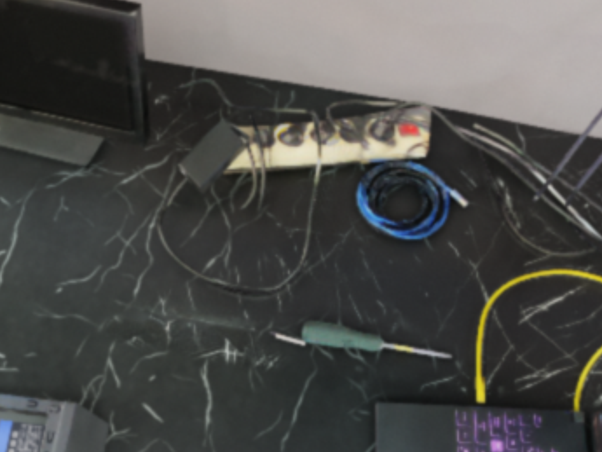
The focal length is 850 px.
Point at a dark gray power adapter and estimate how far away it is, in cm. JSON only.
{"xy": [199, 157], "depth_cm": 118.8}
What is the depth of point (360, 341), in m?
1.10
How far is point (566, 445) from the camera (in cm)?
103.7
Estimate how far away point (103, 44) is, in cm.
104.0
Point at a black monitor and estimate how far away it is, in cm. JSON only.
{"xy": [47, 67], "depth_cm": 109.4}
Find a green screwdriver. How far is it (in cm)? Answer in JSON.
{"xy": [335, 339], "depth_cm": 109.8}
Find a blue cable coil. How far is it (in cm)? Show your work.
Pixel: (421, 187)
Opposite edges: (373, 168), (436, 231)
Apparent span = √((436 - 373)² + (231 - 168)²) = 89 px
Physical span ≈ 12.4 cm
Distance = focal length · physical span / apparent span = 850 · 12.4 / 89 = 118.4 cm
